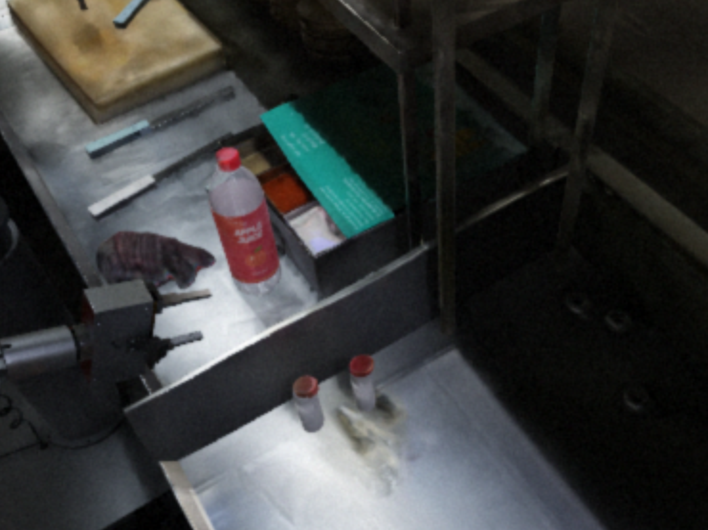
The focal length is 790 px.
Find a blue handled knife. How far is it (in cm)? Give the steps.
Pixel: (117, 136)
Edges: (87, 152), (233, 88)
Size in the image = sqrt((233 - 87)^2 + (152 - 88)^2) = 159 px
Real size ≈ 31.3 cm
Distance from the camera = focal length * real size / size in the image = 790 * 31.3 / 159 = 155.5 cm
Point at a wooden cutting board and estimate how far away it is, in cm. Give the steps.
Pixel: (165, 66)
Edges: (49, 64), (181, 5)
Size in the image = sqrt((181 - 49)^2 + (64 - 5)^2) = 145 px
Real size ≈ 30.1 cm
Distance from the camera = focal length * real size / size in the image = 790 * 30.1 / 145 = 164.0 cm
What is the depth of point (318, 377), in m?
1.222
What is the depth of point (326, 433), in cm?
118.0
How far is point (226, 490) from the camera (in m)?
1.125
